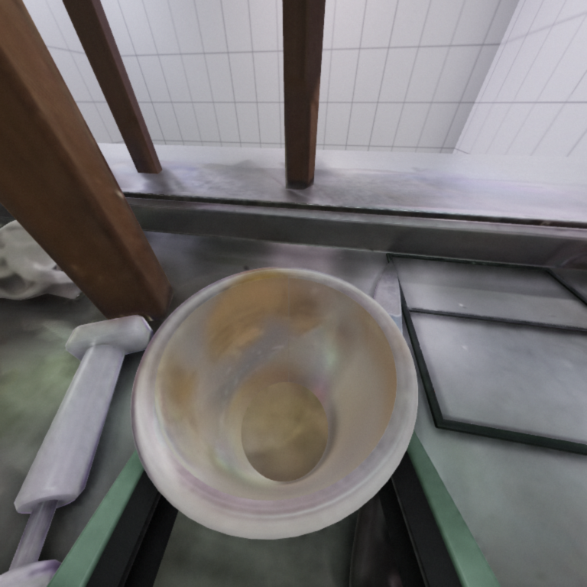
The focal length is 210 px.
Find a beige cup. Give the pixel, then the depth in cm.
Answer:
[279, 439], 11.5 cm

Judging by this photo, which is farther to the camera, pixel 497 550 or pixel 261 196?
pixel 261 196

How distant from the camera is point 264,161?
0.541 m

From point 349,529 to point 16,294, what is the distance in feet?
1.137

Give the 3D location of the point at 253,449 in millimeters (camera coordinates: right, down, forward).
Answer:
(-21, 82, 111)

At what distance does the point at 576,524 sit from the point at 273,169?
57.8cm

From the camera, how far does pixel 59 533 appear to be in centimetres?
10.4

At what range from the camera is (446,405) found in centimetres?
14.9

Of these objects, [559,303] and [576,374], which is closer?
[576,374]

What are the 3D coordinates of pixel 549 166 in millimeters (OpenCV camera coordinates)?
(616, -306, 505)

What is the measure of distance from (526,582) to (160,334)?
188 mm

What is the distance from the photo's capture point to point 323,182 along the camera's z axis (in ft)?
1.313

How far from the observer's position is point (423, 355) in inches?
7.01

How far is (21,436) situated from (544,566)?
11.60 inches

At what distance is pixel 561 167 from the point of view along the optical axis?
1.618ft

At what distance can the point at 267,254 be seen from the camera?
29.7cm

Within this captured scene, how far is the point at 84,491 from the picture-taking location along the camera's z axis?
0.380 ft
